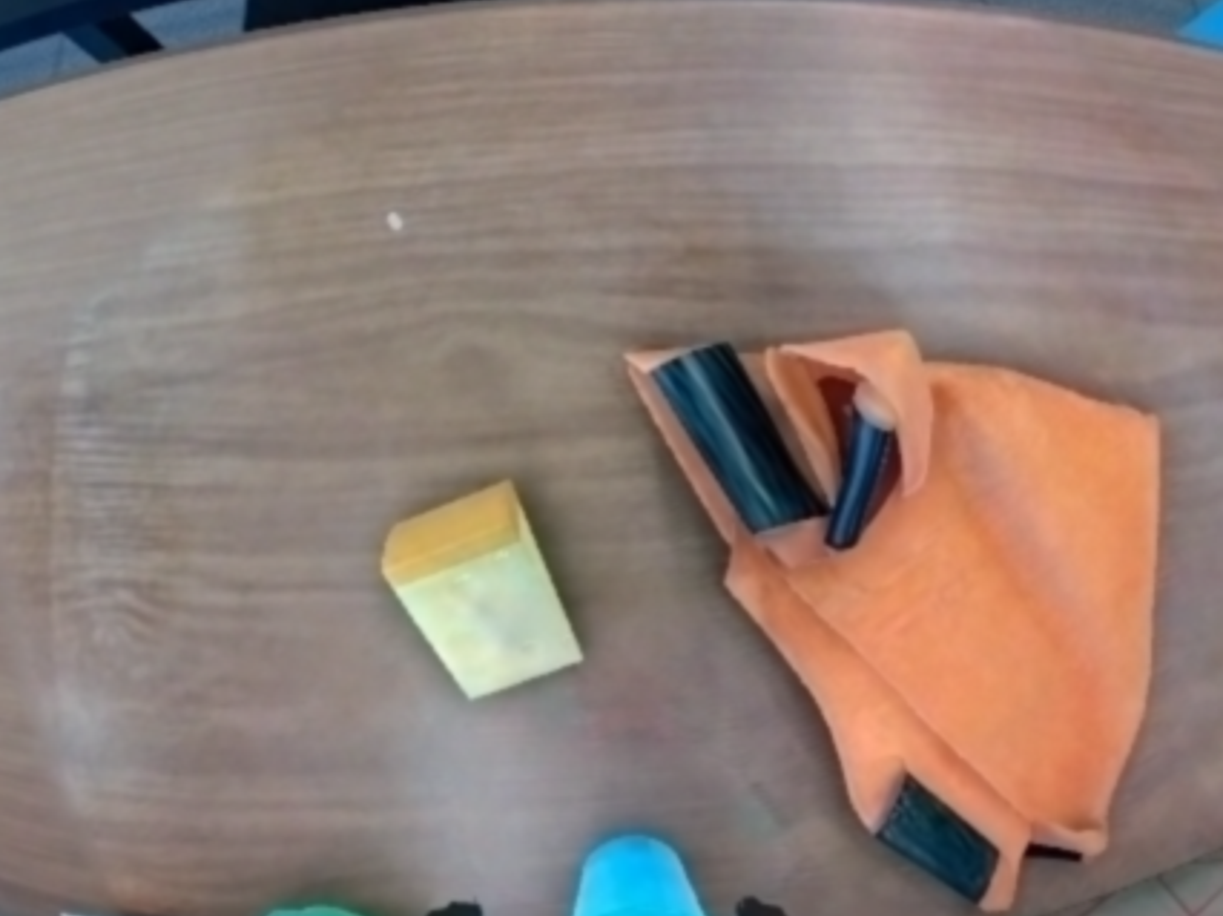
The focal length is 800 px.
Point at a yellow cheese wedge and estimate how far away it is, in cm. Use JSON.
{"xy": [486, 633], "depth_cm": 21.4}
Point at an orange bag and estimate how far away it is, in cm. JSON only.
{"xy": [851, 509], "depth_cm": 20.1}
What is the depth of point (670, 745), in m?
0.227
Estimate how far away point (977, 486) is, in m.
0.221
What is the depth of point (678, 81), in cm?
24.1
